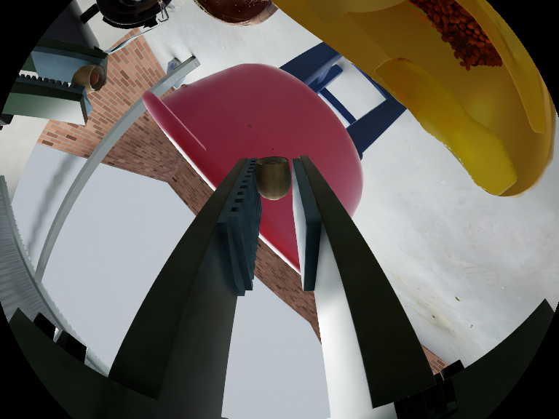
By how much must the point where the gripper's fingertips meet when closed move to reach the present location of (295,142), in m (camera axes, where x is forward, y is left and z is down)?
(0.081, -0.015, -0.047)

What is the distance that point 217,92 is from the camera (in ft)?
0.530

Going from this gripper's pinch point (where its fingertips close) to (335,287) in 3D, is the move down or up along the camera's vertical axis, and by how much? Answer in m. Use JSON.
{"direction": "down", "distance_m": 0.022}

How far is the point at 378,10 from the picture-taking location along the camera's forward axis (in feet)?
0.520

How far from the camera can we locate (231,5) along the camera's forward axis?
15.19 inches

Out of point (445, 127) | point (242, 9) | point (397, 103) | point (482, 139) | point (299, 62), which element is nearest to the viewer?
point (482, 139)

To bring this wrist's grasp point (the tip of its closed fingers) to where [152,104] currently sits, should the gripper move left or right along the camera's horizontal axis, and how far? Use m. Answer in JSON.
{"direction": "left", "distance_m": 0.104}

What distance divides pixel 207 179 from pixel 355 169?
0.158 meters

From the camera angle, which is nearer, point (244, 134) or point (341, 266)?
point (341, 266)

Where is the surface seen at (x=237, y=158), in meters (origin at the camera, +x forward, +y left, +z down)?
(0.146, 0.031, -0.038)

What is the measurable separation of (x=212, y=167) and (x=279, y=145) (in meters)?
0.062

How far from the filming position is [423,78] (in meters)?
0.112

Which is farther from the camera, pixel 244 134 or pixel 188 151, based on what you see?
pixel 244 134

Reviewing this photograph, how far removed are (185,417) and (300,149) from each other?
6.85 inches

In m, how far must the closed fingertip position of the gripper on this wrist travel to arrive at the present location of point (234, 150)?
0.077

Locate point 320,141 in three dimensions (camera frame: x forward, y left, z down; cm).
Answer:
(17.6, -3.8, -6.2)

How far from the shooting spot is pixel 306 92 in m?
0.178

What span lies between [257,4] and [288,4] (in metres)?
0.419

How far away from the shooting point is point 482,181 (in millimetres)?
117

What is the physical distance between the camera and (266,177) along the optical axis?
6.9cm

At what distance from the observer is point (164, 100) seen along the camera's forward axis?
6.82 inches

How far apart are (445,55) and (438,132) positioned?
19.3 centimetres

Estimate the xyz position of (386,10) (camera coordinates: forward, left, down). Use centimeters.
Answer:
(15.6, -15.1, -28.0)

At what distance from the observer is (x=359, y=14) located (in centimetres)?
16.7

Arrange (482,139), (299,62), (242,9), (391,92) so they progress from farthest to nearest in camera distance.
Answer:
(242,9) → (299,62) → (391,92) → (482,139)

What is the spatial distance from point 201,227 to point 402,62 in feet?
0.629
